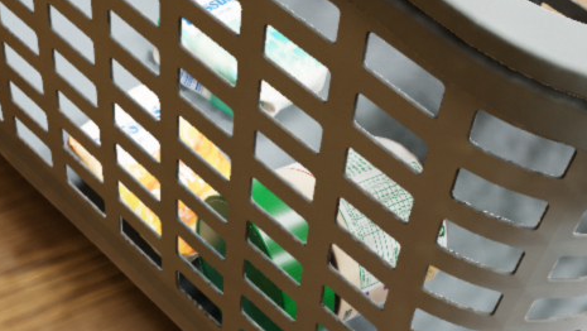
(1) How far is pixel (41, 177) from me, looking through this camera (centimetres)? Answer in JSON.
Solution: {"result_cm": 54.6}
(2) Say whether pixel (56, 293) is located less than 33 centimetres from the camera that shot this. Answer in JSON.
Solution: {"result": false}
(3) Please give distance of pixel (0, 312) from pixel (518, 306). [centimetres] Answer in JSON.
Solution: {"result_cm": 26.5}
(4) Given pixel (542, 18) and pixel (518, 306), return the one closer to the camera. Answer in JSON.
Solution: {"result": "pixel (542, 18)"}
